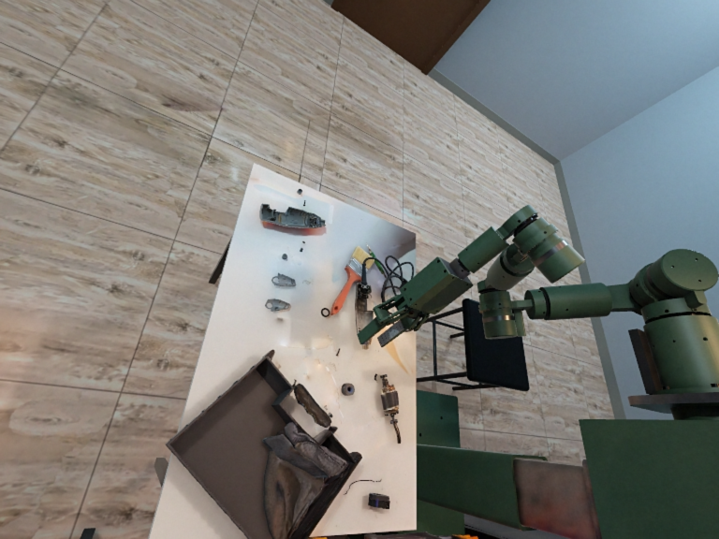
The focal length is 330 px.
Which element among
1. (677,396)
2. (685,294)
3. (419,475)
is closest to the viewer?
(677,396)

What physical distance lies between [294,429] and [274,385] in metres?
0.091

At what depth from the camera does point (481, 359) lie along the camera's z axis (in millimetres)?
1442

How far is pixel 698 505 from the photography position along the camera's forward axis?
50.1cm

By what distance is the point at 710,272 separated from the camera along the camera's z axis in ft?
1.997

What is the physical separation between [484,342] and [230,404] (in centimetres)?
118.9

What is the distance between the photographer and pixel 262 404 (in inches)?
24.93

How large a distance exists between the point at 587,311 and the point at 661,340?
5.09 inches

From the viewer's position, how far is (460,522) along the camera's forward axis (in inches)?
49.73

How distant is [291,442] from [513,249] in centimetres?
52.6

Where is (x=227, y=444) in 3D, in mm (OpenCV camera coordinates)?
(-229, 306, 582)

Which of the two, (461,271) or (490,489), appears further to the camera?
(490,489)

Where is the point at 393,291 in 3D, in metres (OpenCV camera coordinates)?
(0.090, 0.058, 0.879)

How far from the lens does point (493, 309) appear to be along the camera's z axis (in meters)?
0.755

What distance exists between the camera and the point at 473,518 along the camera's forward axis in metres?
1.459

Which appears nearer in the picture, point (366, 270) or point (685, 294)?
point (685, 294)

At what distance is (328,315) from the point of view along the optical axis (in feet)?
2.549
